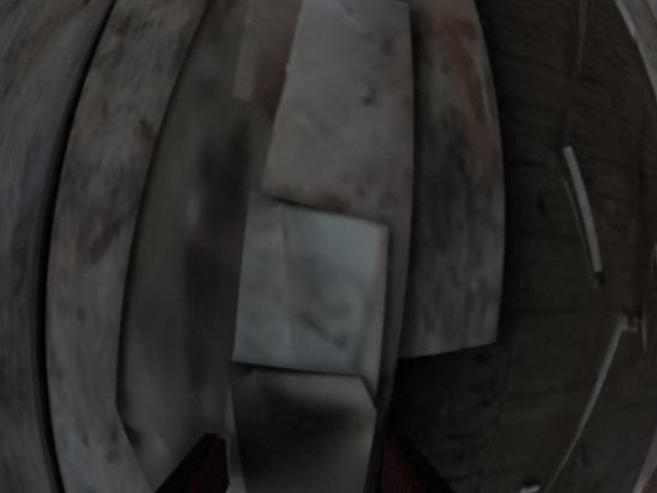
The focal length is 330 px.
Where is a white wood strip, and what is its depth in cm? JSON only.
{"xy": [323, 322], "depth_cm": 10.6}
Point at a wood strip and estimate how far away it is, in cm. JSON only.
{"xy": [358, 37], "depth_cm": 12.2}
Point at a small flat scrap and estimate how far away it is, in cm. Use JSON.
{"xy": [298, 488], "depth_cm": 9.6}
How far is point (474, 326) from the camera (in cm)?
11.2
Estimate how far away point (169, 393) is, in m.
0.11
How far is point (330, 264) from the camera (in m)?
0.11
